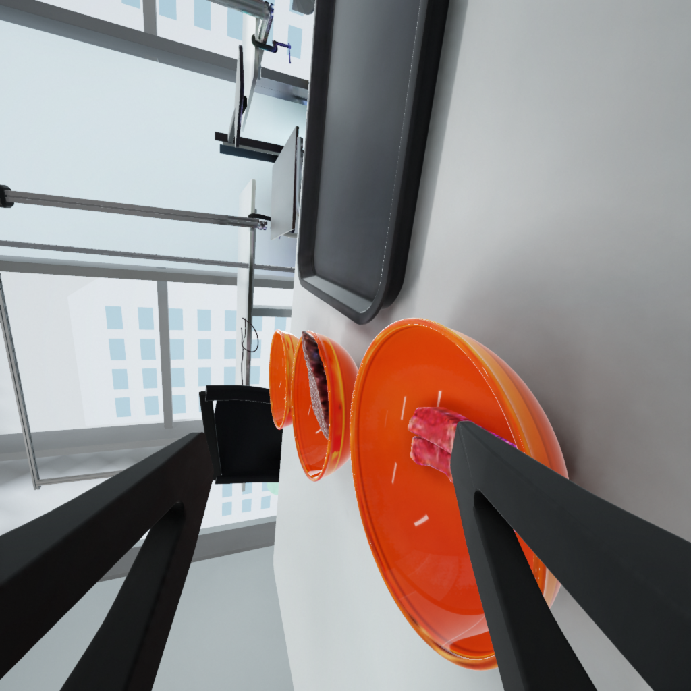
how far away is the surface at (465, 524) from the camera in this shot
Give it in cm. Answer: 7.2 cm
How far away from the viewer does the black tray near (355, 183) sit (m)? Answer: 0.371 m
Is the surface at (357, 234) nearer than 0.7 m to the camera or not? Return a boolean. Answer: true
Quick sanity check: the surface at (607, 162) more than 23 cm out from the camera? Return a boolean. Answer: false
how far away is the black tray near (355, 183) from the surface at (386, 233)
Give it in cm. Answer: 10.4 cm
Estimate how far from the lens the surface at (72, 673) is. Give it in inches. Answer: 2.1 in
